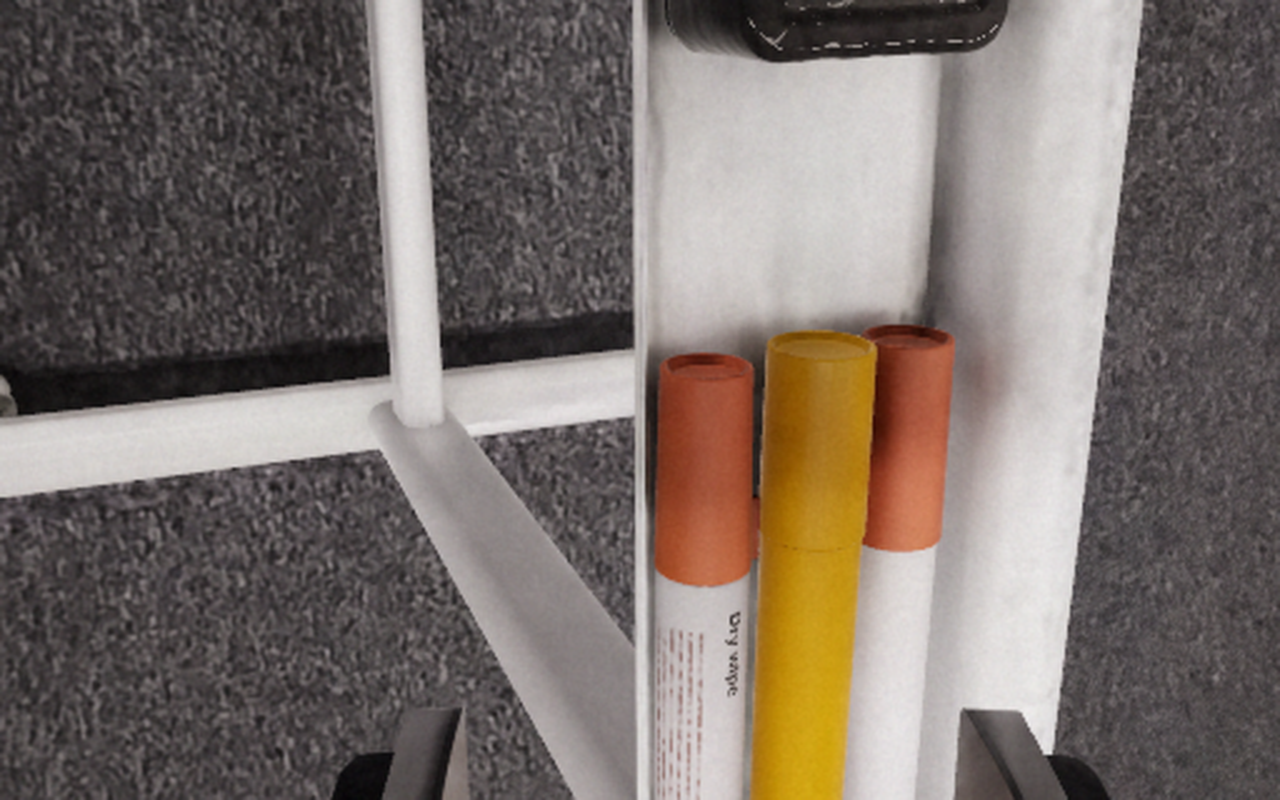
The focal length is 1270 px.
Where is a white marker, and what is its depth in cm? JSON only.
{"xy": [711, 708], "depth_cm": 24.6}
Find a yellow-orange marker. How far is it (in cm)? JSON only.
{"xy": [806, 711], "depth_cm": 25.2}
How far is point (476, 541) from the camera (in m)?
0.694
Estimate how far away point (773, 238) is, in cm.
24.0
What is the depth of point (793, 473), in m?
0.237
